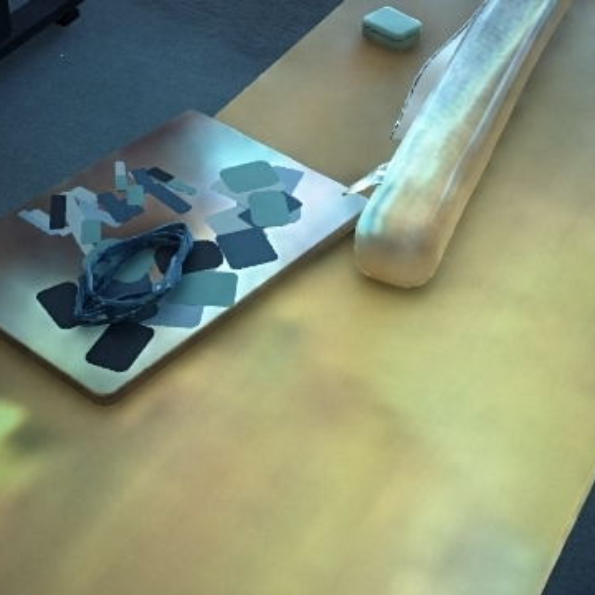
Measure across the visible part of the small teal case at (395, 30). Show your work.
Physical span ≈ 6.1 cm
Opposite edges: (364, 16), (417, 41)
Span in pixels = √((417 − 364)² + (41 − 16)²) = 59 px
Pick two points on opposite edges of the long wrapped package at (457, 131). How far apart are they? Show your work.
Physical span ≈ 9.1 cm
Opposite edges: (405, 105), (492, 149)
Span in pixels = √((492 − 405)² + (149 − 105)²) = 97 px
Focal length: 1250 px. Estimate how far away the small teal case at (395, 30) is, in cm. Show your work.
Depth = focal length × physical span ÷ span in pixels = 1250 × 6.1 ÷ 59 = 129.2 cm
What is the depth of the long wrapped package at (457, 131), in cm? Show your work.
Depth = focal length × physical span ÷ span in pixels = 1250 × 9.1 ÷ 97 = 117.3 cm
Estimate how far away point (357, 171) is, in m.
1.13
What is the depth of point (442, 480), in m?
0.86
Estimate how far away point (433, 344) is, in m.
0.96
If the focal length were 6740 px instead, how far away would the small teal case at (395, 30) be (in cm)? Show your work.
Depth = focal length × physical span ÷ span in pixels = 6740 × 6.1 ÷ 59 = 696.8 cm
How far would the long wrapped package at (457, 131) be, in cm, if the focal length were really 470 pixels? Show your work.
Depth = focal length × physical span ÷ span in pixels = 470 × 9.1 ÷ 97 = 44.1 cm
